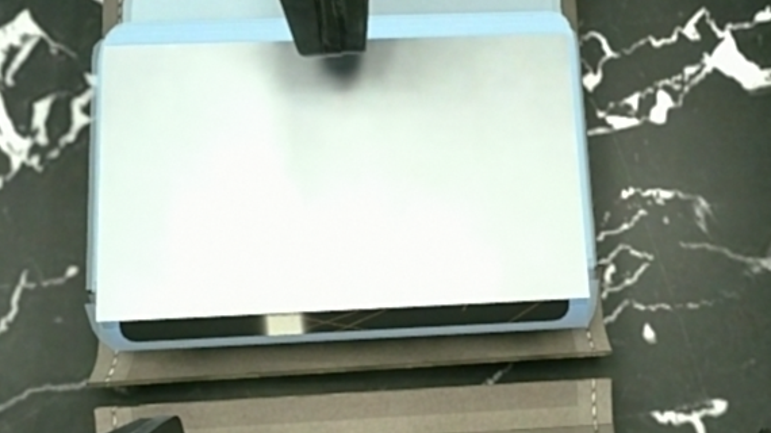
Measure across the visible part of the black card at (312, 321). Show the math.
Actual span ≈ 8.5 cm
Endpoints: (120, 331), (569, 309)
Apparent span = sqrt((569 - 120)^2 + (331 - 309)^2) = 450 px
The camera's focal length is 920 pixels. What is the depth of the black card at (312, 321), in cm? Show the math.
Distance from the camera = focal length * actual span / apparent span = 920 * 8.5 / 450 = 17.4 cm
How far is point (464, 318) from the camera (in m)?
0.178
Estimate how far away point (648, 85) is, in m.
0.211
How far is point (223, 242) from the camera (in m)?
0.177
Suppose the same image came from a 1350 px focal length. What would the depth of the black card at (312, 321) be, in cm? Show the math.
Distance from the camera = focal length * actual span / apparent span = 1350 * 8.5 / 450 = 25.5 cm
